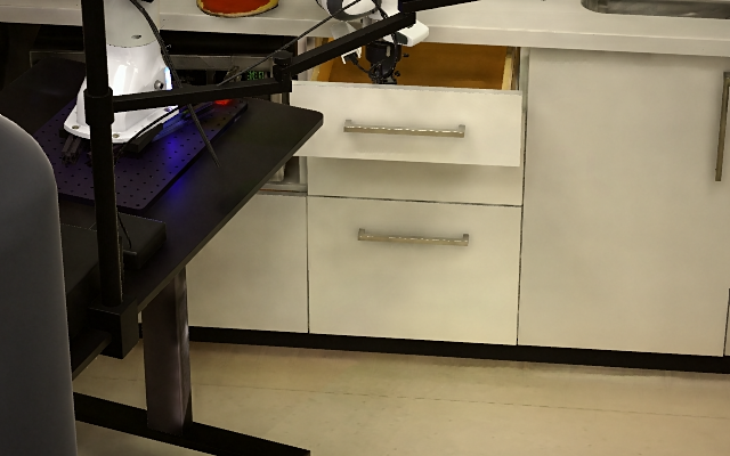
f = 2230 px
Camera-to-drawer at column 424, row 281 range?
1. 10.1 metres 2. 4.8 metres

2

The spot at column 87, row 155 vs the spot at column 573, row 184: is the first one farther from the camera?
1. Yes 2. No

2

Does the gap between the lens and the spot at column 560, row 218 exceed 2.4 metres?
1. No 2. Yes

2

